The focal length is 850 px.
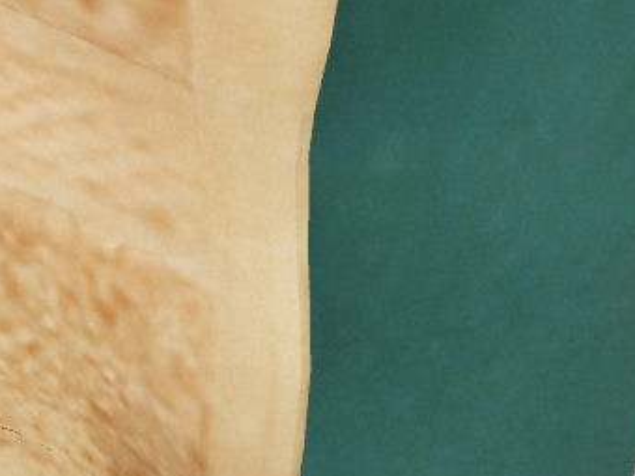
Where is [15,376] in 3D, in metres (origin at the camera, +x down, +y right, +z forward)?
(0.016, -0.035, 0.097)

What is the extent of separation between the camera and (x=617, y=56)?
13.8 centimetres

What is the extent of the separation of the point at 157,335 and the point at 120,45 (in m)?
0.031

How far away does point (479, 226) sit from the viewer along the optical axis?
0.499 ft

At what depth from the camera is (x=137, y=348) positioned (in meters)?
0.081

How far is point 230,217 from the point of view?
0.071 meters

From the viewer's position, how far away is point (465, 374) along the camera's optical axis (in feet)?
0.556

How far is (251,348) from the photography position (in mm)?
77

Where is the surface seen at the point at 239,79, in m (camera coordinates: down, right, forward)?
(-0.010, -0.005, 0.056)

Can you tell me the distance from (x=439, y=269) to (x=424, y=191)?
0.017 m

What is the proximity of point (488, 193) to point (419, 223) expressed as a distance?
1.3 cm

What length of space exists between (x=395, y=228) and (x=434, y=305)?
19 millimetres

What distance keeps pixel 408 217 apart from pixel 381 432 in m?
0.051

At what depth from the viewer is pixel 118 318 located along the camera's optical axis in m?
0.082

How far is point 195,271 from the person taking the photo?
0.076 meters

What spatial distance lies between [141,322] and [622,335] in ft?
0.377

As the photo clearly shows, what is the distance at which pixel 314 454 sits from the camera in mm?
179

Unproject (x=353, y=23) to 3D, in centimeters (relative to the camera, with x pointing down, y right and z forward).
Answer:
(-3.3, 0.5, 13.2)
